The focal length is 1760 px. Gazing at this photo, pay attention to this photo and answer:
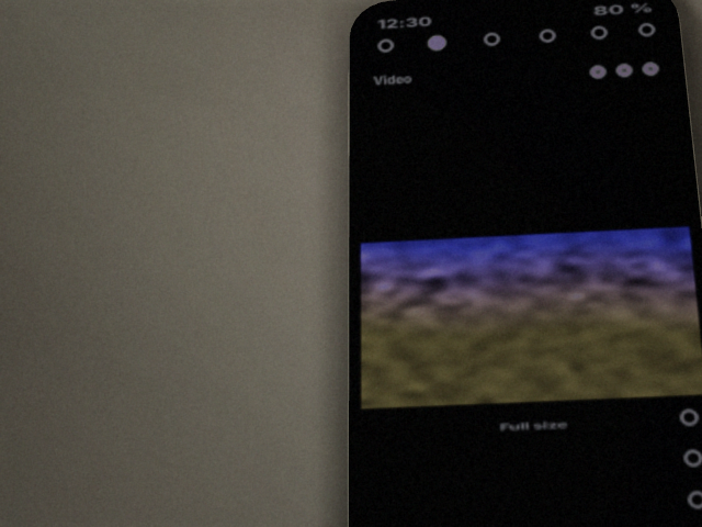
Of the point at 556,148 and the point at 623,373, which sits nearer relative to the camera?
the point at 623,373

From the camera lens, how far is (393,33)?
41.8cm

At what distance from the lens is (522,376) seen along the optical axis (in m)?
0.372

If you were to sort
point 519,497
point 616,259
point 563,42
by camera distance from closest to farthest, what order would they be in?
point 519,497 → point 616,259 → point 563,42

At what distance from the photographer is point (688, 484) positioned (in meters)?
0.357

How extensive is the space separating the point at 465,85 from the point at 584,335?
0.070m

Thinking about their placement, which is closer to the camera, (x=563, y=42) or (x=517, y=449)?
(x=517, y=449)

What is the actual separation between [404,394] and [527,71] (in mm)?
86

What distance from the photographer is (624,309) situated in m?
0.377

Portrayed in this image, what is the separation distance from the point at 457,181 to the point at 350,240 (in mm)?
28

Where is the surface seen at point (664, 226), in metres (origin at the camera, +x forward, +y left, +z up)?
(0.385, -0.068, 0.008)

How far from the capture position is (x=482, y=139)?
0.401 m

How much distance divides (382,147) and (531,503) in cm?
9.2

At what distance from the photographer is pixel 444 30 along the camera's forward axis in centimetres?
41.6

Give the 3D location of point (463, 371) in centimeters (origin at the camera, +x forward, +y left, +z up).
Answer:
(37.4, -2.4, -2.3)

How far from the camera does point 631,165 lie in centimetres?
39.4

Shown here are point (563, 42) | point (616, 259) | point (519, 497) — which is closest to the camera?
point (519, 497)

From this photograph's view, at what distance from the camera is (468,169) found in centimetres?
39.8

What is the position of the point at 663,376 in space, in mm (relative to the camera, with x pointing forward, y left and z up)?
(369, -65, -24)

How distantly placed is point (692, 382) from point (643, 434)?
0.016 m

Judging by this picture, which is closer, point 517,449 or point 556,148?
point 517,449

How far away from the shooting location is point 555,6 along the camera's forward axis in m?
0.416

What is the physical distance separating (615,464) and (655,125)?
83 millimetres
